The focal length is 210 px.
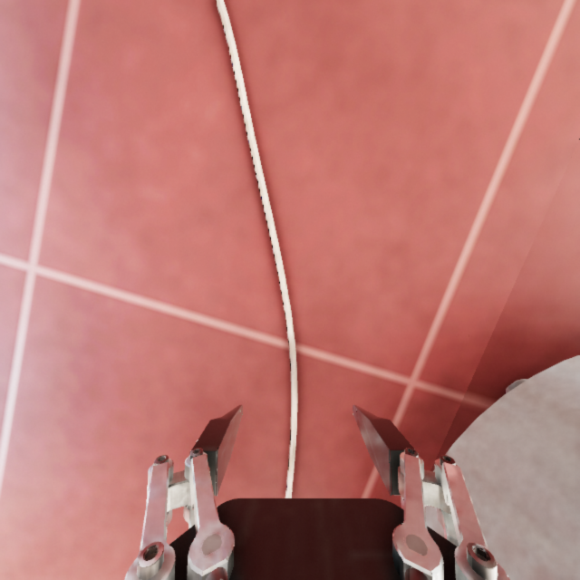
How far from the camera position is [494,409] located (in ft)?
0.529

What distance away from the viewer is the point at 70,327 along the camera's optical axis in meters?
0.216

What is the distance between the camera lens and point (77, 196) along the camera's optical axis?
200 mm

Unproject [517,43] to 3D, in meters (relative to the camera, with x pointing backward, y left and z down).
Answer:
(-0.184, -0.196, -0.214)

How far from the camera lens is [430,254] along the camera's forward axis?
207mm

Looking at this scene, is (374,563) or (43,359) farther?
(43,359)

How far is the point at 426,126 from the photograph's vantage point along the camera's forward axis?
0.631ft

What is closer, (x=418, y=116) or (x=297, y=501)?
(x=297, y=501)

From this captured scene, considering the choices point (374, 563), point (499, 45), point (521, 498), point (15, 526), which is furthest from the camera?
point (15, 526)

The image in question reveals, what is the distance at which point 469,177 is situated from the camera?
0.649 feet

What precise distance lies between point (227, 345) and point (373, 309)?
0.154 meters

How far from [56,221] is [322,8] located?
306mm

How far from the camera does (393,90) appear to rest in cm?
18.9

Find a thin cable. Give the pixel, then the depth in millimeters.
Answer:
(293, 444), 225 millimeters

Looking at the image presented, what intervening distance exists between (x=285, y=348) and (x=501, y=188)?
0.842ft

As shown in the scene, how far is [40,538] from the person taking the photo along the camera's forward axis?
0.816ft

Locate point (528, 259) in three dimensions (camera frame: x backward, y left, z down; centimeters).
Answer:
(-20.7, -23.3, -3.0)

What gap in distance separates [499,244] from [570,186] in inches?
3.14
